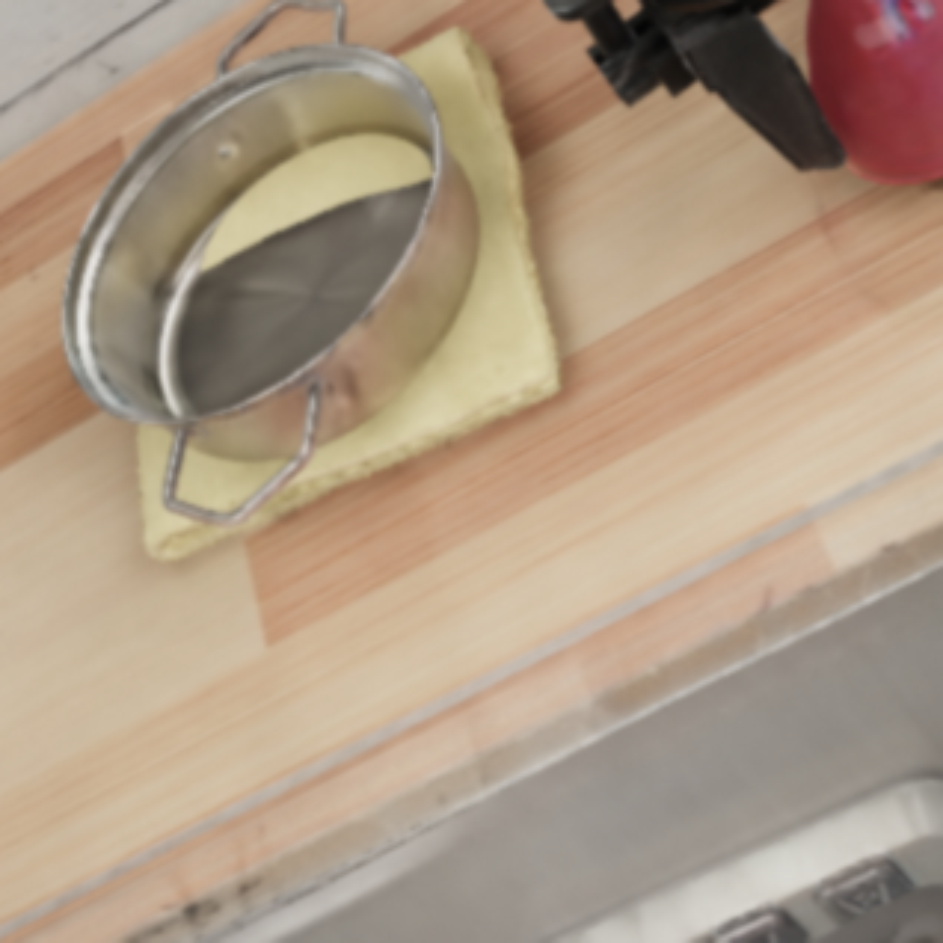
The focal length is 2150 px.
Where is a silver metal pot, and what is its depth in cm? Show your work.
Pixel: (324, 289)
Endpoints: (115, 418), (432, 100)
Apparent size = √((432 − 115)² + (418 − 100)²) = 449 px
Actual size ≈ 9.8 cm
Distance = focal length × actual size / apparent size = 2150 × 9.8 / 449 = 46.9 cm
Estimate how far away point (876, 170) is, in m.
0.424
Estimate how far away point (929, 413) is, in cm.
40.1
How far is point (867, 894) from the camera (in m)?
0.509
